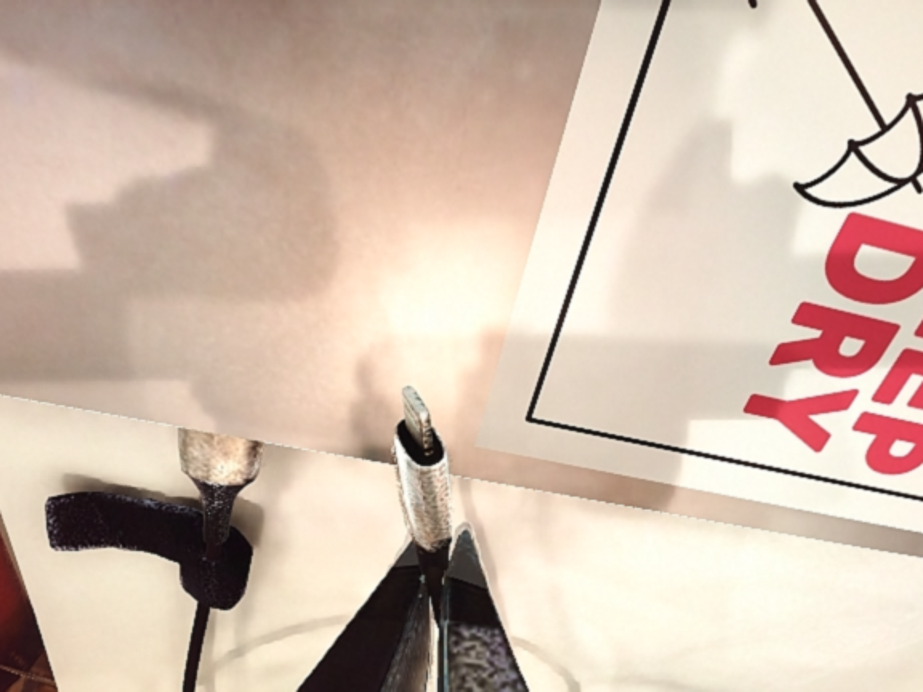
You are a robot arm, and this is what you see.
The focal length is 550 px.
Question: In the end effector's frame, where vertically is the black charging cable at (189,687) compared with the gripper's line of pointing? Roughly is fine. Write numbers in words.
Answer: Six centimetres down.

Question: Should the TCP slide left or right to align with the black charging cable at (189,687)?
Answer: Left.

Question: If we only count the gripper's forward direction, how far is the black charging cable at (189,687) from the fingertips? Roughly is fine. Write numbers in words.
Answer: One centimetre.

